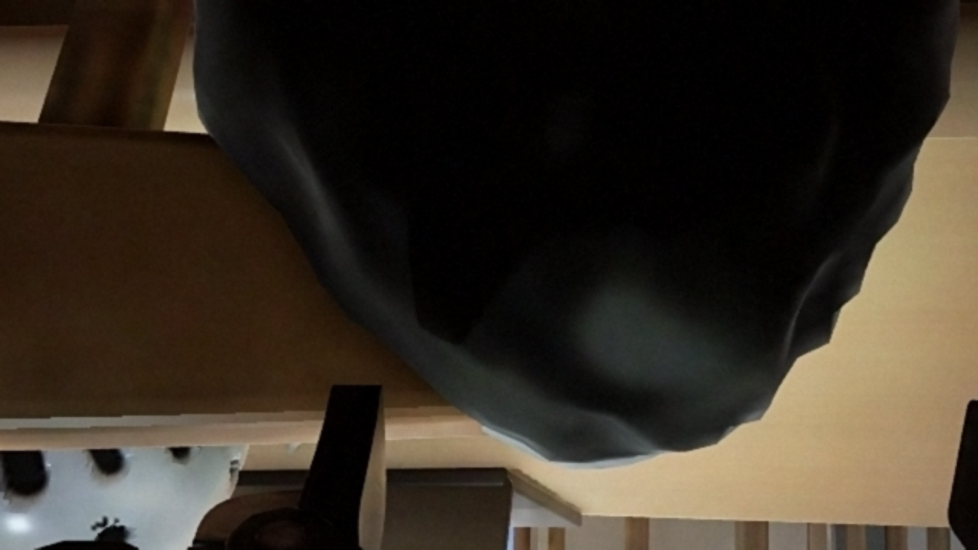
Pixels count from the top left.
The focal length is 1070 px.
Gripper aimed at pixel <391, 327>, within 2 cm? Reply YES or NO. NO.
Gripper aimed at pixel <152, 203>, within 4 cm? Reply YES or NO. NO.
Gripper aimed at pixel <835, 268>, within 2.5 cm? Reply YES or NO. NO.
Is pixel <152, 203> beyond where the jaws end up after a 3.1 cm advance along their pointing direction? Reply YES or NO. YES.
